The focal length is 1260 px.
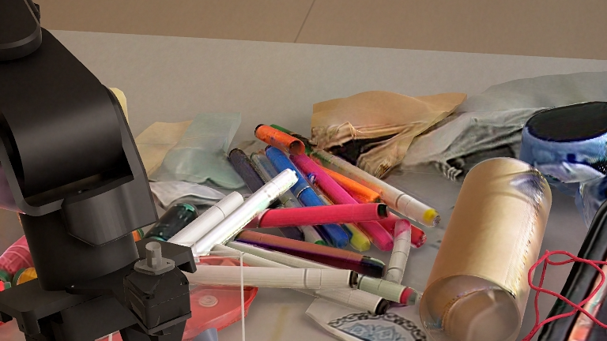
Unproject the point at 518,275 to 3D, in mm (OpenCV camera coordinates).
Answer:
(137, 67, 801)

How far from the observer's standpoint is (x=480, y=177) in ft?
2.924

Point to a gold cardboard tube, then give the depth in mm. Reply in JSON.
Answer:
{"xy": [494, 289], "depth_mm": 798}

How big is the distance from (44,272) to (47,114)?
0.088 metres

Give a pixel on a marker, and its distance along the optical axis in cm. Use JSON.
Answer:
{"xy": [192, 228], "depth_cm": 90.5}

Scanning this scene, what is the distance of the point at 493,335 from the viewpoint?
81.6cm

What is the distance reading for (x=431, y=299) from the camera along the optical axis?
817 mm

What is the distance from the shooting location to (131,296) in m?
0.621

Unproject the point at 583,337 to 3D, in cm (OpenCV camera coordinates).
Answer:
(16.6, 9.9, 74.7)

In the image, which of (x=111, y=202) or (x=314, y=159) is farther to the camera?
(x=314, y=159)

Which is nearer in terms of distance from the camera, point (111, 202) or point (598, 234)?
point (111, 202)

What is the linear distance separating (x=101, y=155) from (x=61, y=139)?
0.086 feet

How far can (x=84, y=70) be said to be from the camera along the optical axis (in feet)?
2.260

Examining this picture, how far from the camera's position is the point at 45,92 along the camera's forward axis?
2.194ft

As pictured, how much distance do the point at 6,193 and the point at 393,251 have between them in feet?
1.067

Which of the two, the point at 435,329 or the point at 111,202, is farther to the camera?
the point at 435,329

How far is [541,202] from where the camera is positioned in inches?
34.80

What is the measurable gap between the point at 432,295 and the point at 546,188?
0.144 metres

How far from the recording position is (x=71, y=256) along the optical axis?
67.2 centimetres
